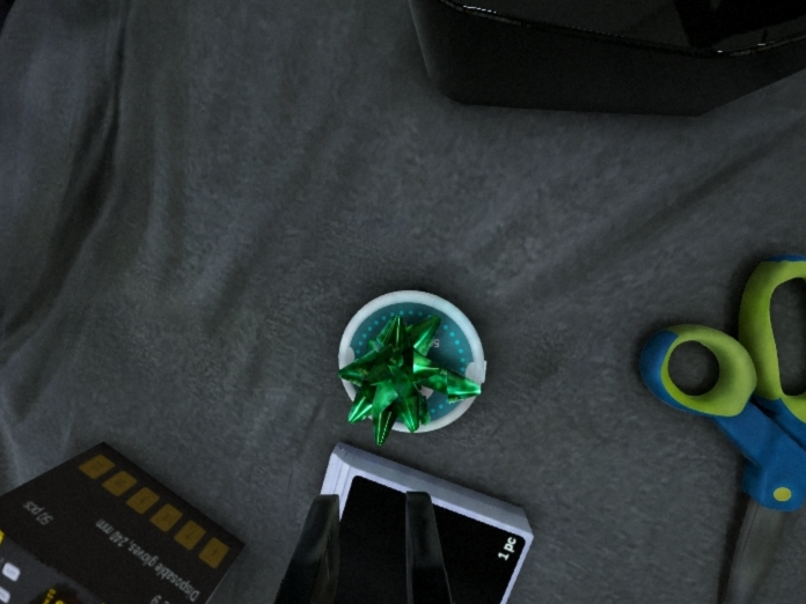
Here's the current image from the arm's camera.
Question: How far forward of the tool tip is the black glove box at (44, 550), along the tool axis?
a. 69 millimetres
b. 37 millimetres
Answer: a. 69 millimetres

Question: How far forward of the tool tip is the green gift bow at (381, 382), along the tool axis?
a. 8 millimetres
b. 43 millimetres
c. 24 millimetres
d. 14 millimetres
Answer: b. 43 millimetres

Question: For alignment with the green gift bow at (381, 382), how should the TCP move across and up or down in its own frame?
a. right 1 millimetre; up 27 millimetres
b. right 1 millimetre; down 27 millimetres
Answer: a. right 1 millimetre; up 27 millimetres

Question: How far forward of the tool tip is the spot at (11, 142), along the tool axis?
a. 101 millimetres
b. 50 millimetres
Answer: a. 101 millimetres

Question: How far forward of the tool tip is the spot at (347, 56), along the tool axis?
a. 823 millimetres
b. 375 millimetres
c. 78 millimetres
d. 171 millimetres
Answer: c. 78 millimetres

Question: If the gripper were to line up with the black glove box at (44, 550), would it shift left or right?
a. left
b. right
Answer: a. left

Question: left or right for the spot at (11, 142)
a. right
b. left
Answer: b. left

